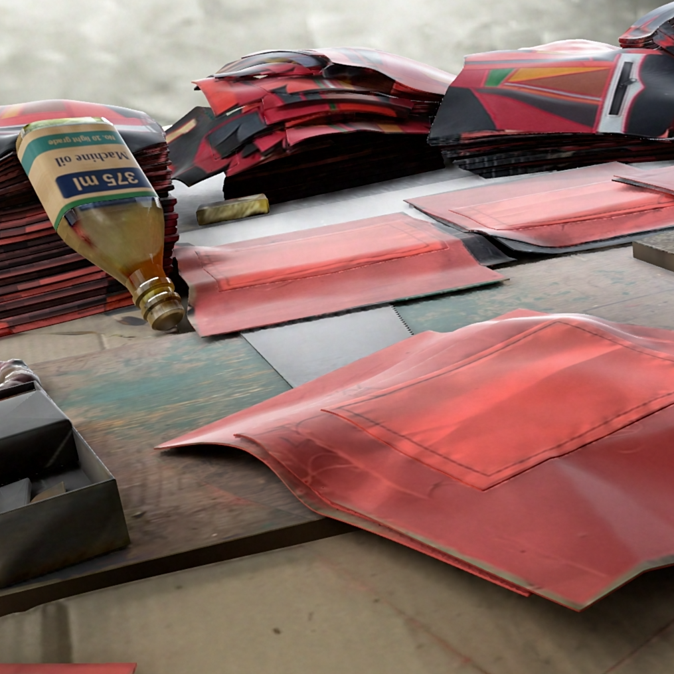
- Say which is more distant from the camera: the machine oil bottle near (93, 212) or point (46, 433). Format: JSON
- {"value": "machine oil bottle near (93, 212)"}
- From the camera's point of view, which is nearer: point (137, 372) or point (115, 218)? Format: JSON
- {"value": "point (137, 372)"}
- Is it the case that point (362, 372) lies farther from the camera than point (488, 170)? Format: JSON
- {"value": false}
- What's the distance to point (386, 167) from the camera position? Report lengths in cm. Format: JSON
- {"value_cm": 119.9}
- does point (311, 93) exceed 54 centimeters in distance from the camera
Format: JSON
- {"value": true}
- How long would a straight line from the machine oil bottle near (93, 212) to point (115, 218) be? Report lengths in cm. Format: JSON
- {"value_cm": 1.6}
